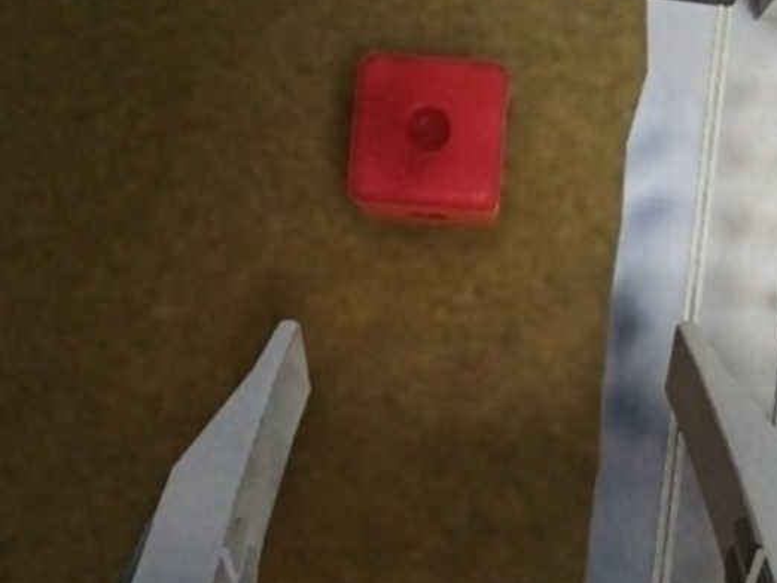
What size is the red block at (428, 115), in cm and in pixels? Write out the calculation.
Actual span ≈ 4.0 cm
Edge pixels: (421, 222), (433, 56)
Span in pixels = √((433 - 421)² + (222 - 56)²) = 166 px
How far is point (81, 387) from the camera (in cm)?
19.4
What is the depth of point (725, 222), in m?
0.200
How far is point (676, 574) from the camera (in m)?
0.191
